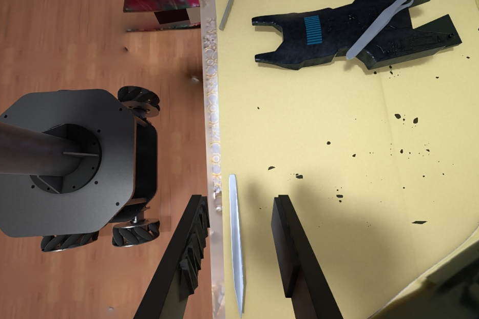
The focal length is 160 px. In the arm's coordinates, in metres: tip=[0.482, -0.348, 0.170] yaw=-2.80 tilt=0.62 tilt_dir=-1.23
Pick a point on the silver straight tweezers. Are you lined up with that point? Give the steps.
Silver straight tweezers: at (237, 244)
Spot straight below the gripper: (240, 200)
Error right in the picture ≈ -0.003 m
Error up in the picture ≈ -0.048 m
Picture right, in the arm's axes = (cos(yaw), sin(yaw)) = (cos(-2.80), sin(-2.80)) = (-0.942, -0.335)
Picture up, in the arm's axes = (-sin(yaw), cos(yaw)) = (0.335, -0.942)
Move = error right × picture right + error up × picture up = -0.003 × (-0.942, -0.335) + (-0.048) × (0.335, -0.942) = (-0.013, 0.046) m
New position = tip + move = (0.482, -0.348) + (-0.013, 0.046) = (0.469, -0.302) m
Distance to move = √((-0.013)² + 0.046²) = 0.048 m
Lined up (within 0.02 m)? 0.048 ≥ 0.02, so no
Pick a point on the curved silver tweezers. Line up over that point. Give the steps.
Curved silver tweezers: at (396, 5)
Spot straight below the gripper: (240, 200)
Error right in the picture ≈ 0.174 m
Error up in the picture ≈ 0.218 m
Picture right, in the arm's axes = (cos(yaw), sin(yaw)) = (cos(-2.80), sin(-2.80)) = (-0.942, -0.335)
Picture up, in the arm's axes = (-sin(yaw), cos(yaw)) = (0.335, -0.942)
Move = error right × picture right + error up × picture up = 0.174 × (-0.942, -0.335) + 0.218 × (0.335, -0.942) = (-0.091, -0.264) m
New position = tip + move = (0.482, -0.348) + (-0.091, -0.264) = (0.391, -0.612) m
Distance to move = √((-0.091)² + (-0.264)²) = 0.279 m
Already lined up (within 0.02 m)? 0.279 ≥ 0.02, so no
